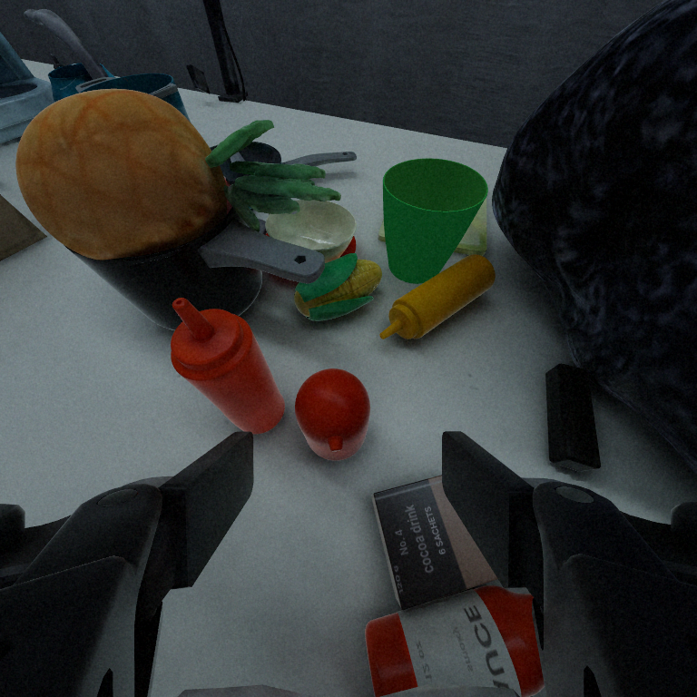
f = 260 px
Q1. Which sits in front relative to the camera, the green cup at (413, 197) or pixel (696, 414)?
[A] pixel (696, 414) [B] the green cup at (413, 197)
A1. A

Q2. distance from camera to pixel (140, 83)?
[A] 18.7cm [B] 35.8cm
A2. B

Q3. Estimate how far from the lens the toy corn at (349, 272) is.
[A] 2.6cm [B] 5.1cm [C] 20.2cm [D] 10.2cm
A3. C

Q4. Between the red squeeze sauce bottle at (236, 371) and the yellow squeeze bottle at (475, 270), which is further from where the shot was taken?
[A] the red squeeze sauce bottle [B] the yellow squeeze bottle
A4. B

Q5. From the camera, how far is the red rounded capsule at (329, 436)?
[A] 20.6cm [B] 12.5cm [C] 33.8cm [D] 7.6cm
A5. B

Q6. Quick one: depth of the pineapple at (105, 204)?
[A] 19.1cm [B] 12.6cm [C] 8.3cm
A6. B

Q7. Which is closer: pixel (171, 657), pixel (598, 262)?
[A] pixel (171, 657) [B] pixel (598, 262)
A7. A

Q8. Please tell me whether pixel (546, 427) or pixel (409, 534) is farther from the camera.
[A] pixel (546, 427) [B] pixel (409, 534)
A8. A

